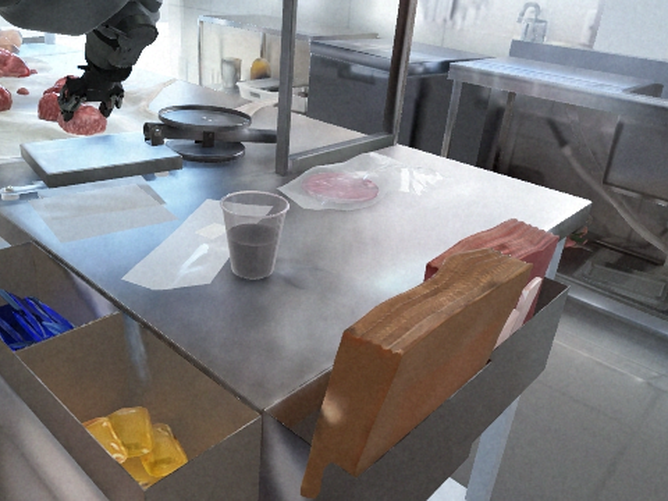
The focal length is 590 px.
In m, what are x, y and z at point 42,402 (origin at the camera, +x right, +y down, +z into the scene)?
(-0.244, 0.127, 0.479)

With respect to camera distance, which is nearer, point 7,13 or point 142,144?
point 7,13

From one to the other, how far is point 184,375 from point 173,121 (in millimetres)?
533

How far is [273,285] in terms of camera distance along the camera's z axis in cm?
63.7

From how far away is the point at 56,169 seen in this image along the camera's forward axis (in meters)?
0.812

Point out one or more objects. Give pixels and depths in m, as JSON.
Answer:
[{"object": "raw red meat portion", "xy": [92, 118], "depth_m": 1.012}, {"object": "translucent plastic wrapper", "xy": [195, 259], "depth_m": 0.664}]

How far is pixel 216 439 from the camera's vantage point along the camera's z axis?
20.31 inches

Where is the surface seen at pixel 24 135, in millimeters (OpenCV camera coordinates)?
(-551, -204, 1020)

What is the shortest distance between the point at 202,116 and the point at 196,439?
63.7 centimetres

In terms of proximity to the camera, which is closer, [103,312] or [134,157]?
[103,312]

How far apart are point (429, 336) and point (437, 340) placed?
0.072 ft

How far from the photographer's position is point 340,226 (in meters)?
0.798

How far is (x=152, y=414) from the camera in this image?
0.591 meters

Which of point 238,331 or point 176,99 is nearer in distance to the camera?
point 238,331

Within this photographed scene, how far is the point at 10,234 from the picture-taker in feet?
2.407

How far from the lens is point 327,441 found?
1.358ft

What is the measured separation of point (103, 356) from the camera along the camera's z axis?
573 mm

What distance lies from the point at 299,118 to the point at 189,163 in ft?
1.319
